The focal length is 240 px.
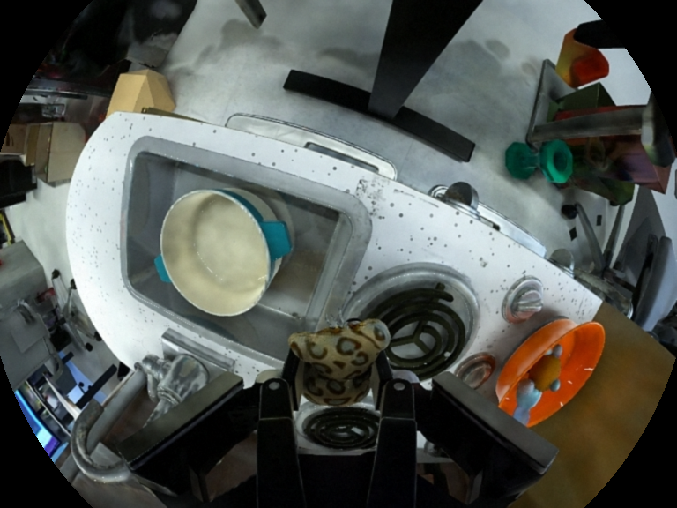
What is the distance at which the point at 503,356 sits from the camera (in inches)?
8.54

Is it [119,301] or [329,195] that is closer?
[329,195]

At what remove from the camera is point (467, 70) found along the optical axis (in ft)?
1.846

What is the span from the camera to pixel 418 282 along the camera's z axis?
0.188 m

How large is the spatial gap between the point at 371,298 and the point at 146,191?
25.7 cm

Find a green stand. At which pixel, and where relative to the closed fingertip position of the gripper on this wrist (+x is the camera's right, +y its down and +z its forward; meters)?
(558, 159), offset (0.654, -0.337, 0.340)

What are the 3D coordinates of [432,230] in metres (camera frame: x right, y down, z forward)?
(0.073, -0.018, 0.179)

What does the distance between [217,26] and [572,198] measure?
60.89 inches

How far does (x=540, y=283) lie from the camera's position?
0.183 meters

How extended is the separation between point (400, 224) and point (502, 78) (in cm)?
87.0

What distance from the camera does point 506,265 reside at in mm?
184

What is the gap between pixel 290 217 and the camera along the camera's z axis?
25.0 cm

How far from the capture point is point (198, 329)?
0.220m

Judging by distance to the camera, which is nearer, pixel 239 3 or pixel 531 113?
pixel 239 3

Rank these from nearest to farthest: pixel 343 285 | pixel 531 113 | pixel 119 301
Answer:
pixel 343 285 < pixel 119 301 < pixel 531 113

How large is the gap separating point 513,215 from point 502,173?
159 mm

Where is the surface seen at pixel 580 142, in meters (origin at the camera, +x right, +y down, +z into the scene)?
(0.704, -0.324, 0.400)

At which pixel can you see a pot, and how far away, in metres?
[201, 246], 0.258 metres

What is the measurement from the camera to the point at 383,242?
184 millimetres

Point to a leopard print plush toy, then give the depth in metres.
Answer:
(331, 372), 0.101 metres
